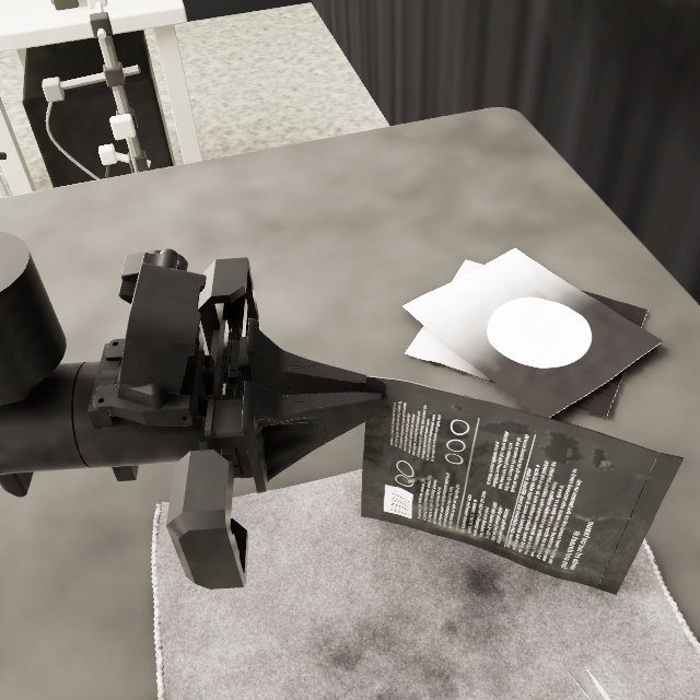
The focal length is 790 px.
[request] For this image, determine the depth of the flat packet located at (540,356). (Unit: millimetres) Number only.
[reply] 598
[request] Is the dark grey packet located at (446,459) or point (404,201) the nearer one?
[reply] dark grey packet located at (446,459)
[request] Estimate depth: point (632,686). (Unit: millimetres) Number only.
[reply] 424
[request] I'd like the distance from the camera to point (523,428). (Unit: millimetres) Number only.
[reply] 400
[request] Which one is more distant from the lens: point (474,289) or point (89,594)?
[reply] point (474,289)
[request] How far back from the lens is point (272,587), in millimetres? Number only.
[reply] 479
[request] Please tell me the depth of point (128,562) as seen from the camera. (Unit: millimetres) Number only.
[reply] 500
